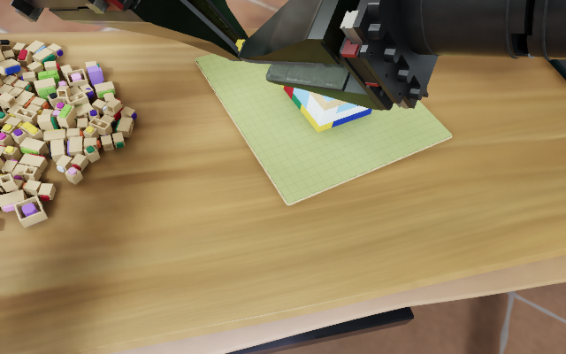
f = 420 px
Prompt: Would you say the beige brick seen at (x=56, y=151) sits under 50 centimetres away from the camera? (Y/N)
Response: Y

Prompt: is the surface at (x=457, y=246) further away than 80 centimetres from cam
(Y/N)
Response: N

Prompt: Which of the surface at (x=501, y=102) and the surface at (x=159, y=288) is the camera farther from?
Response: The surface at (x=501, y=102) is deeper.

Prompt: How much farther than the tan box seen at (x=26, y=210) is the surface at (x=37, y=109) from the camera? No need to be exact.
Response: 6 centimetres farther.

